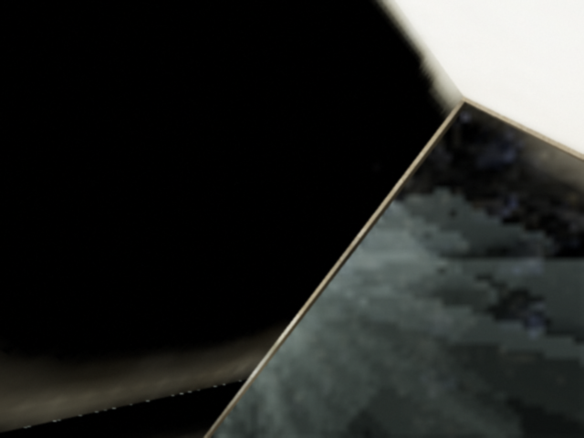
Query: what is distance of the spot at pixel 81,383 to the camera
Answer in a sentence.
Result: The depth of the spot at pixel 81,383 is 6.2 ft.
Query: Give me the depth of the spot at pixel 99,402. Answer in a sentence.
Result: From where the picture was taken, the spot at pixel 99,402 is about 6.8 ft away.
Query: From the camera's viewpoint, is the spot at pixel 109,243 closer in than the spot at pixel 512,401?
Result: yes
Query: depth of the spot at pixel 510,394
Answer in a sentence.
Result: The spot at pixel 510,394 has a depth from the camera of 6.2 ft.
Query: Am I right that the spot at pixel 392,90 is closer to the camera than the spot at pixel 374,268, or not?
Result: yes
